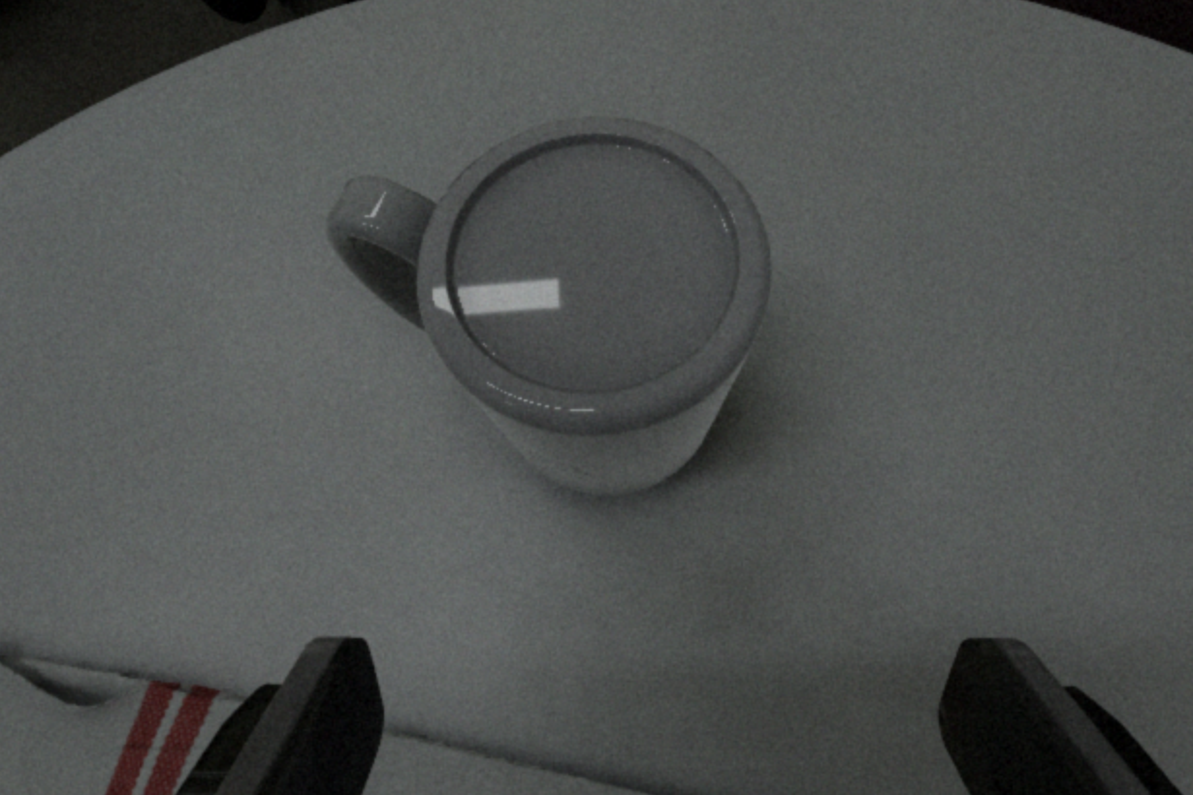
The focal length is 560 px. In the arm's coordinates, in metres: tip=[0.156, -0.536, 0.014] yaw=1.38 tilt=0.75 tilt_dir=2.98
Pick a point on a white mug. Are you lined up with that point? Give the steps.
White mug: pixel (608, 297)
Spot straight below the gripper: (643, 592)
Offset right in the picture ~ -0.008 m
Offset up in the picture ~ 0.065 m
Picture right, in the arm's axes = (cos(yaw), sin(yaw)) = (cos(1.38), sin(1.38)) = (0.190, 0.982)
Picture up, in the arm's axes = (-sin(yaw), cos(yaw)) = (-0.982, 0.190)
Move = offset right * picture right + offset up * picture up = -0.008 * (0.190, 0.982) + 0.065 * (-0.982, 0.190) = (-0.065, 0.004) m
Target = tip + move = (0.156, -0.536) + (-0.065, 0.004) = (0.091, -0.532) m
Length of the move = sqrt((-0.065)**2 + 0.004**2) = 0.065 m
Lined up (within 0.02 m)? 0.065 >= 0.02, so no
